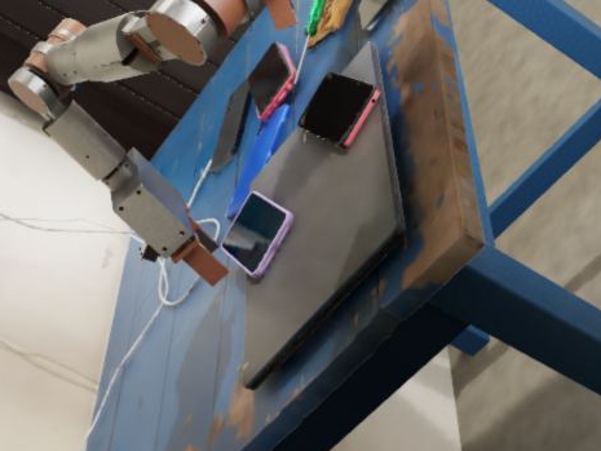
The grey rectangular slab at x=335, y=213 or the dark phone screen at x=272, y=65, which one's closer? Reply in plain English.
Between the dark phone screen at x=272, y=65 and the grey rectangular slab at x=335, y=213, the one that comes first in depth is the grey rectangular slab.
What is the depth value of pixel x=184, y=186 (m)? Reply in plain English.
The distance from the camera to pixel x=184, y=186 is 1.73 metres.
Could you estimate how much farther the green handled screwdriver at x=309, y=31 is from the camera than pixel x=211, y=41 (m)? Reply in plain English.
From the camera, the green handled screwdriver at x=309, y=31 is more distant than pixel x=211, y=41 by 0.53 metres.
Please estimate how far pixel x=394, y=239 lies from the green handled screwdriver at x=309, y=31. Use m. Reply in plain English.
The straight-line distance between pixel x=394, y=239 and the green handled screwdriver at x=309, y=31 is 0.58 metres.
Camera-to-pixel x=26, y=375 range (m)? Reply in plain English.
The range from the camera to pixel x=26, y=375 is 1.57 metres.
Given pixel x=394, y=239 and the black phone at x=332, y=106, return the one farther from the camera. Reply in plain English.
Of pixel x=394, y=239 and the black phone at x=332, y=106, the more distant from the viewpoint is the black phone at x=332, y=106.
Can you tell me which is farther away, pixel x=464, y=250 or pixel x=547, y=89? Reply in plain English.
In this photo, of pixel x=464, y=250 and pixel x=547, y=89, the more distant one is pixel x=547, y=89.
